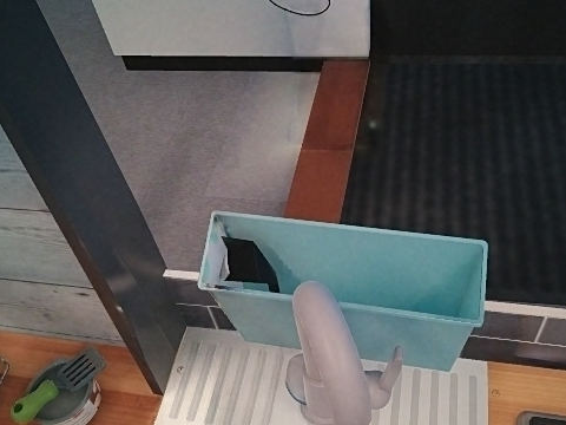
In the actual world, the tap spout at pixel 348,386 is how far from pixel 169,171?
1.284 m
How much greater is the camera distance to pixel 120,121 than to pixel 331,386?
1.381 m
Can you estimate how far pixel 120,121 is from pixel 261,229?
1.359 m
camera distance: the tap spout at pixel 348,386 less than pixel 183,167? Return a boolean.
True
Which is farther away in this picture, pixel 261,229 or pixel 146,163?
Pixel 146,163
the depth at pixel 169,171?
1.565 m
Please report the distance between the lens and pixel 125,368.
0.619 m
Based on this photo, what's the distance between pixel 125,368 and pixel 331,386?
0.339 m
